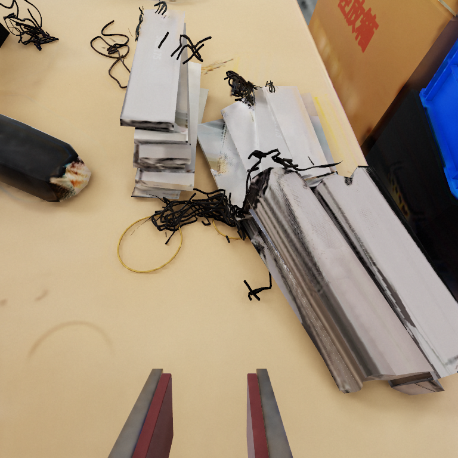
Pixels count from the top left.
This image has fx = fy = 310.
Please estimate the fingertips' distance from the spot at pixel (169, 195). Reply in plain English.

The spot at pixel (169, 195) is located 0.174m from the end effector's fingertips.

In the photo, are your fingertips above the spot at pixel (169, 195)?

No.

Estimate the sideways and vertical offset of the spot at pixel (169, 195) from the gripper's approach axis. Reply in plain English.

To center the spot at pixel (169, 195) on the tool axis, the gripper moves 0.042m left and 0.062m up.

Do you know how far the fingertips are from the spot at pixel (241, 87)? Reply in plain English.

Right now, the spot at pixel (241, 87) is 0.266m from the gripper tips.

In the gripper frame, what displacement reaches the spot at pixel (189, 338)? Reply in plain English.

In the end effector's own frame, reaching the spot at pixel (189, 338) takes a move of 0.019m left, 0.025m down and 0.089m forward.

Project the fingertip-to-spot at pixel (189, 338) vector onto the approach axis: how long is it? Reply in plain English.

Measured along the approach axis, the fingertips are short of the spot at pixel (189, 338) by 0.089m.

